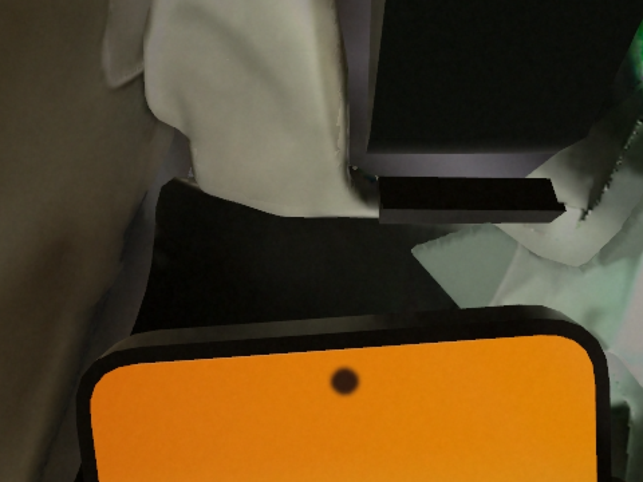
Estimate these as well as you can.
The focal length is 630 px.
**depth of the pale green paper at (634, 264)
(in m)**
0.168 metres

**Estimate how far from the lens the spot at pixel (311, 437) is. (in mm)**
94 millimetres

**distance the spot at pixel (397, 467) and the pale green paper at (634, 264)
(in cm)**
10.7 centimetres

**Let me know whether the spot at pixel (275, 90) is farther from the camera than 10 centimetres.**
Yes

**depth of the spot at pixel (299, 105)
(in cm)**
16.7 centimetres

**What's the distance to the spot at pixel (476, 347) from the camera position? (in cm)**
9.2 centimetres

